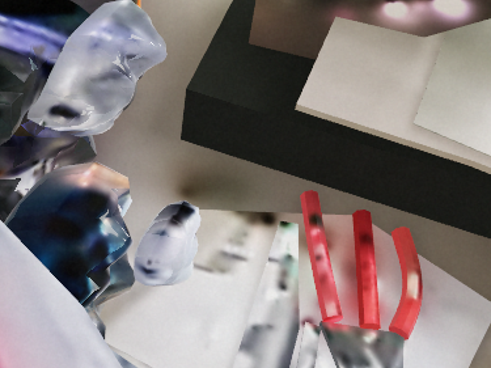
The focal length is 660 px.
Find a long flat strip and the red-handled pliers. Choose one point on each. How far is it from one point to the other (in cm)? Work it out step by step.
Long flat strip: pixel (272, 334), depth ≈ 40.7 cm
Red-handled pliers: pixel (359, 350), depth ≈ 41.0 cm
Offset across the image ≈ 5.5 cm
Depth offset = 41.0 − 40.7 = 0.3 cm
Distance = √(offset across the image² + depth offset²) = √(5.5² + 0.3²) = 5.5 cm
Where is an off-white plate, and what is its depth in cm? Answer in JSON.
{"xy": [372, 91], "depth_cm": 43.1}
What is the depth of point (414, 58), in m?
0.461
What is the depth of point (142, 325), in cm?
40.5
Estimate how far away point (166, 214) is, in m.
0.353
